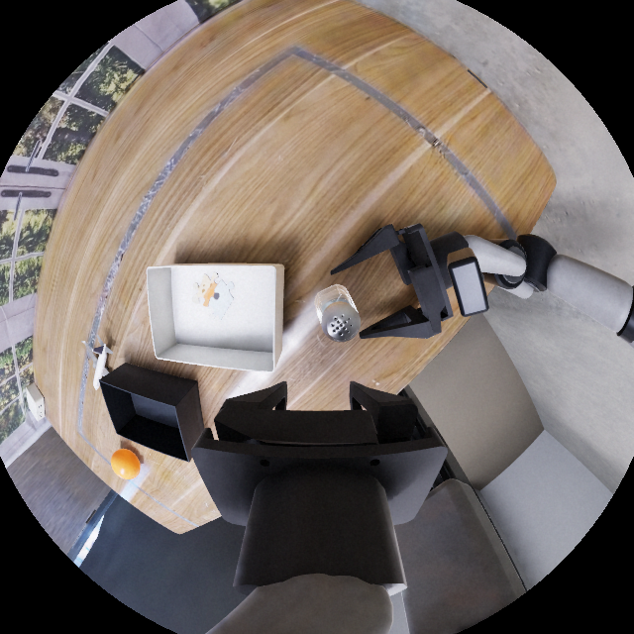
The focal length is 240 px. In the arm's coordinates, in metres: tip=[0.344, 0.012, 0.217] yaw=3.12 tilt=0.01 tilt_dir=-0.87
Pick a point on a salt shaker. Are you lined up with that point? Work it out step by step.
Salt shaker: at (337, 293)
Going straight down, the gripper lands at: (318, 334)
Offset right in the picture ≈ 0.019 m
Offset up in the picture ≈ 0.062 m
Picture right, in the arm's axes = (cos(yaw), sin(yaw)) = (cos(3.12), sin(3.12)) = (-1.000, 0.022)
Picture up, in the arm's axes = (-sin(yaw), cos(yaw)) = (-0.022, -1.000)
Move = offset right * picture right + offset up * picture up = 0.019 * (-1.000, 0.022) + 0.062 * (-0.022, -1.000) = (-0.020, -0.062) m
Target = tip + move = (0.344, 0.012) + (-0.020, -0.062) = (0.324, -0.050) m
Length of the move = sqrt((-0.020)^2 + (-0.062)^2) = 0.065 m
Lined up (within 0.02 m)? 0.065 >= 0.02, so no
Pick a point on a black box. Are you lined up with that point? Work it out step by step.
Black box: at (140, 412)
Going straight down, the gripper lands at: (318, 334)
Offset right in the picture ≈ -0.341 m
Offset up in the picture ≈ -0.164 m
Picture right, in the arm's axes = (cos(yaw), sin(yaw)) = (cos(3.12), sin(3.12)) = (-1.000, 0.022)
Picture up, in the arm's axes = (-sin(yaw), cos(yaw)) = (-0.022, -1.000)
Move = offset right * picture right + offset up * picture up = -0.341 * (-1.000, 0.022) + (-0.164) * (-0.022, -1.000) = (0.345, 0.156) m
Target = tip + move = (0.344, 0.012) + (0.345, 0.156) = (0.689, 0.168) m
Length of the move = sqrt(0.345^2 + 0.156^2) = 0.379 m
Lined up (within 0.02 m)? 0.379 >= 0.02, so no
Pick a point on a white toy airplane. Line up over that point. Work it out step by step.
White toy airplane: at (101, 366)
Going straight down, the gripper lands at: (318, 334)
Offset right in the picture ≈ -0.398 m
Offset up in the picture ≈ -0.066 m
Picture right, in the arm's axes = (cos(yaw), sin(yaw)) = (cos(3.12), sin(3.12)) = (-1.000, 0.022)
Picture up, in the arm's axes = (-sin(yaw), cos(yaw)) = (-0.022, -1.000)
Move = offset right * picture right + offset up * picture up = -0.398 * (-1.000, 0.022) + (-0.066) * (-0.022, -1.000) = (0.399, 0.057) m
Target = tip + move = (0.344, 0.012) + (0.399, 0.057) = (0.743, 0.069) m
Length of the move = sqrt(0.399^2 + 0.057^2) = 0.403 m
Lined up to begin with (within 0.02 m)? 0.403 >= 0.02, so no
